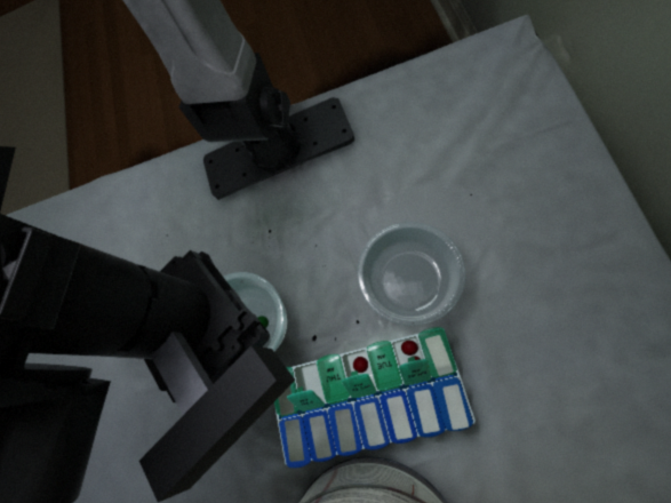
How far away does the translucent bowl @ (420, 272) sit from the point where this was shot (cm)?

38.5 cm

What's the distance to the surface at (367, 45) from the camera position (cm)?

139.5 cm

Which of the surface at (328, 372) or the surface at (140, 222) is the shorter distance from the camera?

the surface at (328, 372)

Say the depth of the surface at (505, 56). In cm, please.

43.8 cm

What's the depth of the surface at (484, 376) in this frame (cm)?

35.0 cm

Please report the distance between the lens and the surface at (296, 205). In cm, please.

44.2 cm

